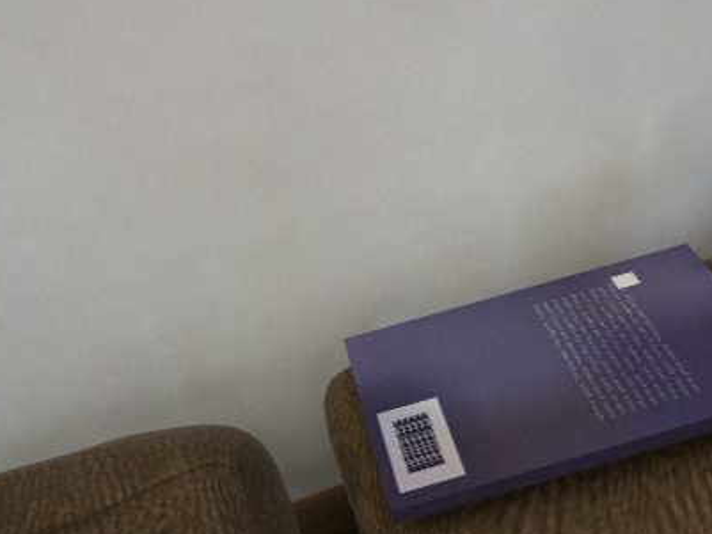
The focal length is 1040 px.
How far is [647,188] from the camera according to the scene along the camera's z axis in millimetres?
805

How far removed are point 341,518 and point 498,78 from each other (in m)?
0.328

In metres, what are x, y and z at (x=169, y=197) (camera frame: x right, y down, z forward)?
(-0.124, -0.046, 0.699)

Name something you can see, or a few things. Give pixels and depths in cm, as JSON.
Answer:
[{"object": "purple book", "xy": [672, 323], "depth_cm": 59.3}]

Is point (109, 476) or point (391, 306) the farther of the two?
point (391, 306)

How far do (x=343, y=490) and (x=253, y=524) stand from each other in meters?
0.180

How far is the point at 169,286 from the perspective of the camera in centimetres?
71.7

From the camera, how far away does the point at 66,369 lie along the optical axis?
28.04 inches

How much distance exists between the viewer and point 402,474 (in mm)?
538

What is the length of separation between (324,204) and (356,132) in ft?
0.183

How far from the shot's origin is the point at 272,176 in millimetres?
716

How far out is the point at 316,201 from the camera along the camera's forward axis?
0.730 meters

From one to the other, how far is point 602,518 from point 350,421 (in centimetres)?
16.0

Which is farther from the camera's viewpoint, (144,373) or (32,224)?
(144,373)

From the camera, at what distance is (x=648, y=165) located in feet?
2.624

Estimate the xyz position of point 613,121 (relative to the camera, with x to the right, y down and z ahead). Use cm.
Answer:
(19.6, -11.1, 78.0)

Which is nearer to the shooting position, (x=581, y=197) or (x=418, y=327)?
(x=418, y=327)

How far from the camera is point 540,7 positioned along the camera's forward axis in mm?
737
